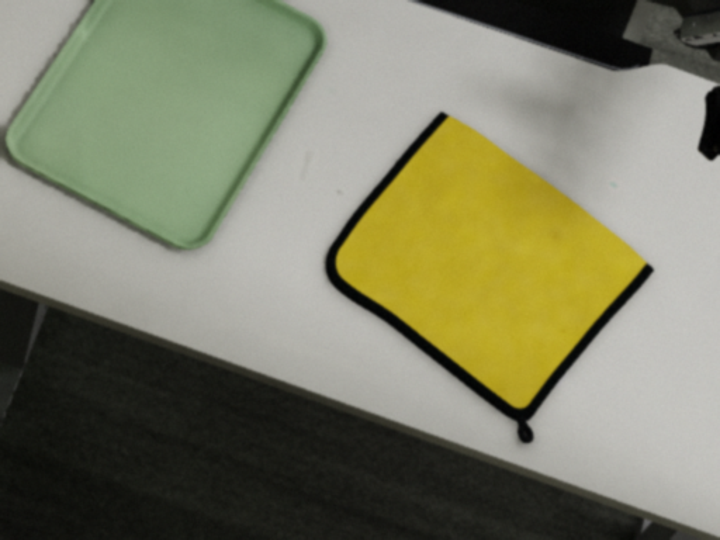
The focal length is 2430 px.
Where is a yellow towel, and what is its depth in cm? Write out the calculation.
Location: (501, 265)
Endpoints: (376, 184), (584, 350)
Size in the image = sqrt((584 - 376)^2 + (350 - 184)^2) = 266 px
Actual size: about 30.6 cm
Depth = focal length * actual size / size in the image = 2430 * 30.6 / 266 = 279.5 cm
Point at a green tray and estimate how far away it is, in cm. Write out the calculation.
Location: (155, 108)
Endpoints: (71, 34), (265, 150)
Size in the image = sqrt((265 - 71)^2 + (150 - 34)^2) = 226 px
Actual size: about 26.2 cm
Depth = focal length * actual size / size in the image = 2430 * 26.2 / 226 = 281.7 cm
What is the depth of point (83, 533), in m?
3.34
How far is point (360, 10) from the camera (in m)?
2.93
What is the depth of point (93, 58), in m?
2.81
